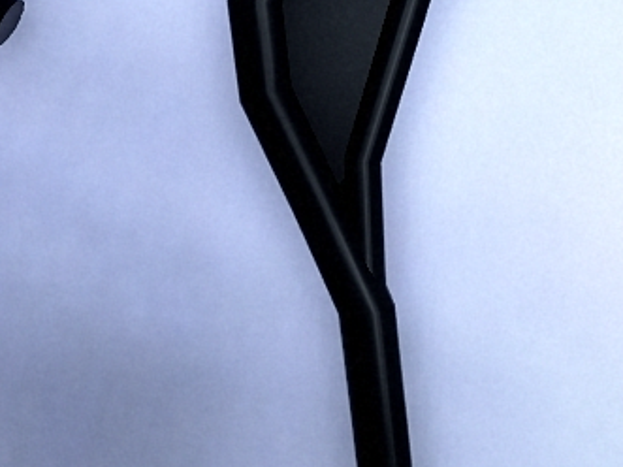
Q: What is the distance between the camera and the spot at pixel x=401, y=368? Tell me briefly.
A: Around 0.241 m.
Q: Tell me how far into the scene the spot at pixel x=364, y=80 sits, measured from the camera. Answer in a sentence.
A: That's 0.230 m.
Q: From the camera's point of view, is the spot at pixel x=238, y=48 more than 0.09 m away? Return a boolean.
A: True
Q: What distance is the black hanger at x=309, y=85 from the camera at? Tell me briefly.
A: Close to 0.231 m.
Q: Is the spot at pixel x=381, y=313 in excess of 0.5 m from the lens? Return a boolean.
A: False
